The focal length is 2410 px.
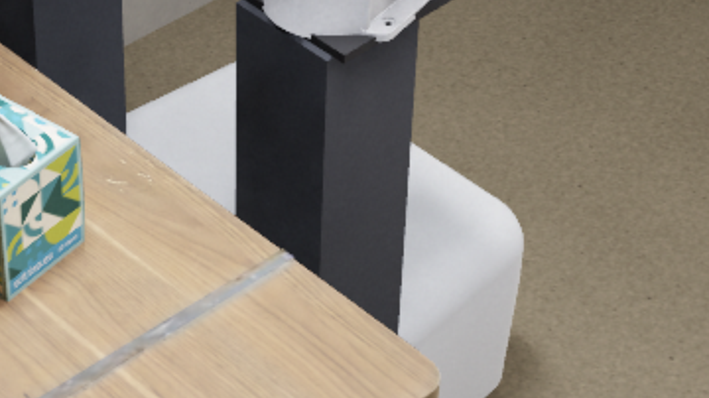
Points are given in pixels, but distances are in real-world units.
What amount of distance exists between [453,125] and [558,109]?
175 millimetres

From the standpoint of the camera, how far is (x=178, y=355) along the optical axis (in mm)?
2180

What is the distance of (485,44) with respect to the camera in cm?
400.2

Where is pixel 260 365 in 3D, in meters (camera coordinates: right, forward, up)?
(-0.085, 2.175, -0.151)

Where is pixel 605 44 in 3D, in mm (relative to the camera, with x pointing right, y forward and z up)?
(416, 4015, 256)

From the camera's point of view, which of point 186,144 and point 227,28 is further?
point 227,28

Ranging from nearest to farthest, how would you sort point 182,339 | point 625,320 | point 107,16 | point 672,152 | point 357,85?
point 182,339
point 357,85
point 107,16
point 625,320
point 672,152

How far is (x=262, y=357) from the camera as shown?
2182mm

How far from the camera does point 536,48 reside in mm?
3999

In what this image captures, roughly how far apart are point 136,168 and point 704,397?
1283 mm

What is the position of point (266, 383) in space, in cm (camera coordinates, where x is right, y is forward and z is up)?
(-7.9, 215.8, -16.5)

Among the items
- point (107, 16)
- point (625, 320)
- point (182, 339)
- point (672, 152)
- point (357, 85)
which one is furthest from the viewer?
point (672, 152)

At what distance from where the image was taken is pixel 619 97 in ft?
12.821

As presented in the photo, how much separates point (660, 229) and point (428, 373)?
1.548 metres

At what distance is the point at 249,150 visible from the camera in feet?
8.877

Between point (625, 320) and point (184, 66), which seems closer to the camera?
point (625, 320)

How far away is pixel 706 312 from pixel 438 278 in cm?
64.9

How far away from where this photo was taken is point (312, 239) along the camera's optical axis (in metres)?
2.695

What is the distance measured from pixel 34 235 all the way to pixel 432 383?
1.287 feet

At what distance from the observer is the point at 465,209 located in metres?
3.115

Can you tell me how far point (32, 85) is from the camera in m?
2.467

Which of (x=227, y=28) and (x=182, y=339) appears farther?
(x=227, y=28)

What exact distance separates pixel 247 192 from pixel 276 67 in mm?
210
